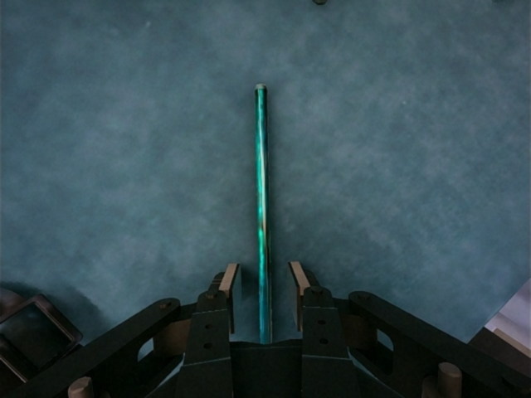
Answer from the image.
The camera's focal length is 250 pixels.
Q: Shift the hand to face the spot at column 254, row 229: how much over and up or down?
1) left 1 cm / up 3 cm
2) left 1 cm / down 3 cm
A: 1
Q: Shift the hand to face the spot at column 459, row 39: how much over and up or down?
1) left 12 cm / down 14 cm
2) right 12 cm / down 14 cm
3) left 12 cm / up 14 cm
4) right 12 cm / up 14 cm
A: 4
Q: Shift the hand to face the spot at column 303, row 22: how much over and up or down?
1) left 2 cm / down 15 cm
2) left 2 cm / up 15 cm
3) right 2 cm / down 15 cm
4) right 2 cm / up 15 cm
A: 4
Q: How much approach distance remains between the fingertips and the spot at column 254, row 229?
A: 1 cm.
